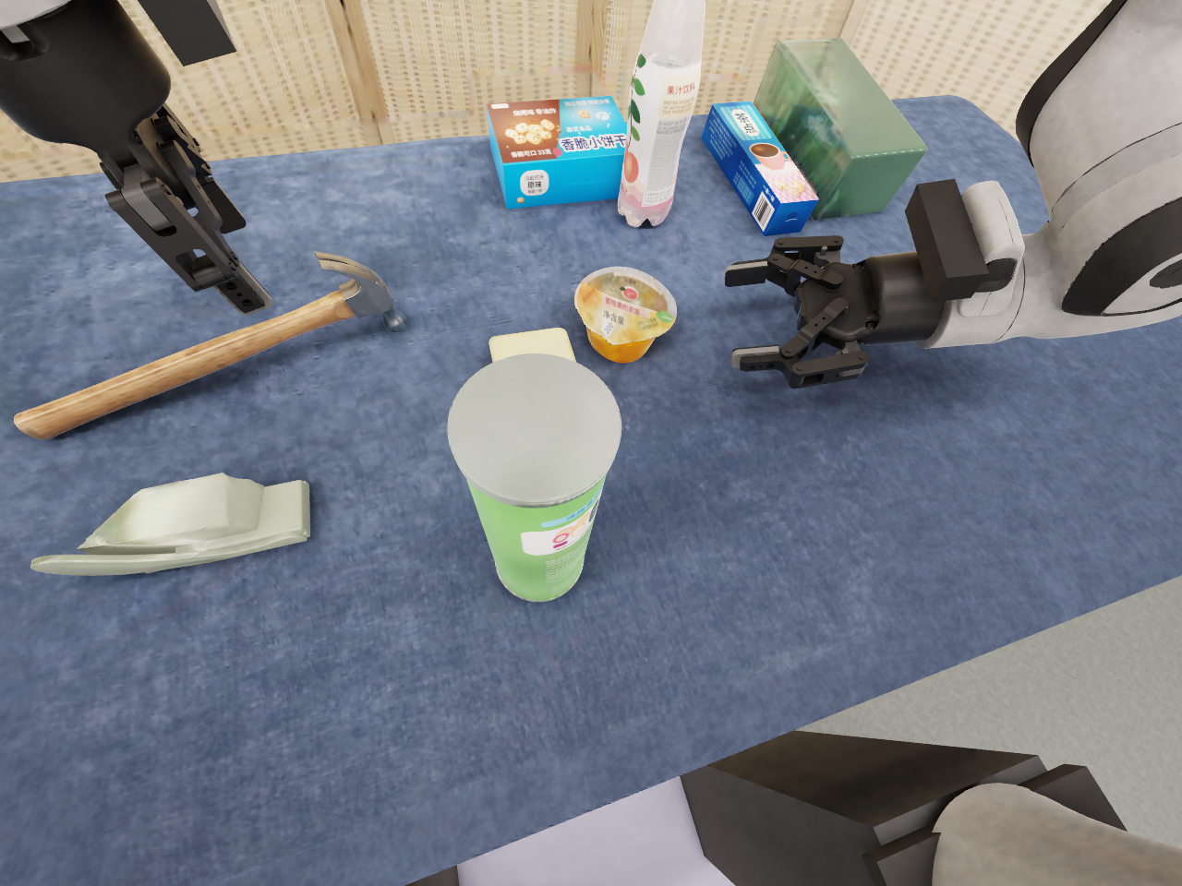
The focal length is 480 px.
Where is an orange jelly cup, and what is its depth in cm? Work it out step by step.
Position in the image: (618, 295)
Edge pixels: (587, 276), (653, 341)
Span in pixels = √((653 - 587)² + (341 - 276)²) = 93 px
Actual span ≈ 9.5 cm
Depth = focal length × actual span / span in pixels = 480 × 9.5 / 93 = 49.0 cm
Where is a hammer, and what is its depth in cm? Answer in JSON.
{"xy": [60, 418], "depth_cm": 37.3}
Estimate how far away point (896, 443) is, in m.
0.456
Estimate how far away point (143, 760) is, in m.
0.294
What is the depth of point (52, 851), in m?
0.271
